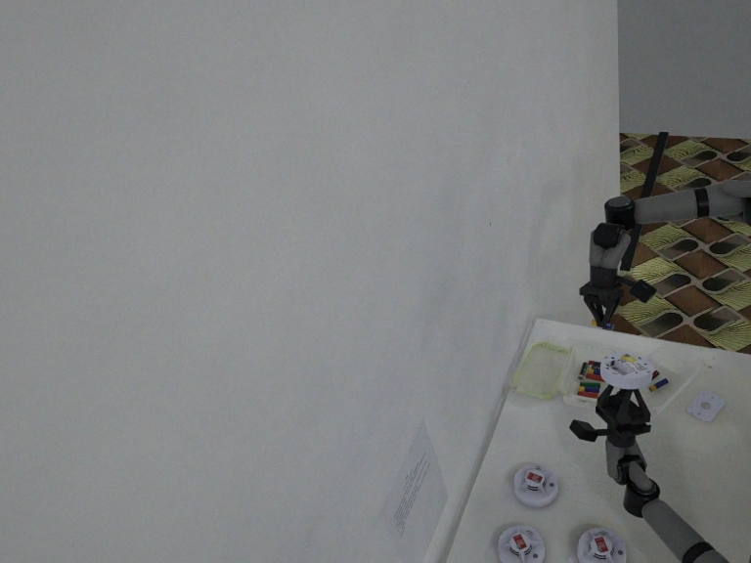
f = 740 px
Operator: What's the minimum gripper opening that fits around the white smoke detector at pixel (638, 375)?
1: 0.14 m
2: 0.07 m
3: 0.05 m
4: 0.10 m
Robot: 4
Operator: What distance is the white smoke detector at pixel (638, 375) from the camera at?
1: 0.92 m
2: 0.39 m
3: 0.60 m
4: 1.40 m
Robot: 4
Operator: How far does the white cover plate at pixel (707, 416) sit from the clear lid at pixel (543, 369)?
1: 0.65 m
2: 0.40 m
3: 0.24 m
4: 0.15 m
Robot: 2
